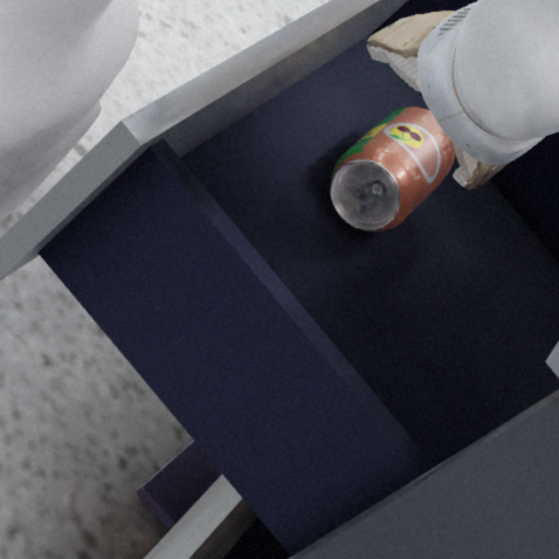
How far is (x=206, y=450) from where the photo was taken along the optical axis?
0.880 meters

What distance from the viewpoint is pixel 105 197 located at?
0.842 m

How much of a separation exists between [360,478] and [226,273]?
0.456 feet

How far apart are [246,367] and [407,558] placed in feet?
0.457

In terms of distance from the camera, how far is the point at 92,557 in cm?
125.9

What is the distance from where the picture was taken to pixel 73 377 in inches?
53.59

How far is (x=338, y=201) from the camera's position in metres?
1.103

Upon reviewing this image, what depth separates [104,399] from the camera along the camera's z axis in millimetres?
1374

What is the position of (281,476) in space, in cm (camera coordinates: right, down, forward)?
(0.1, 11.4, 86.5)

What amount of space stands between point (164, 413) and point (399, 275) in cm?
37.8

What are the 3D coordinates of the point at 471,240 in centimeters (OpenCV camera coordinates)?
(15.8, -3.2, 123.4)

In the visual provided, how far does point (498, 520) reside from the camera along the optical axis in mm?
778

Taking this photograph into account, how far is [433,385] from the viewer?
107.5 cm
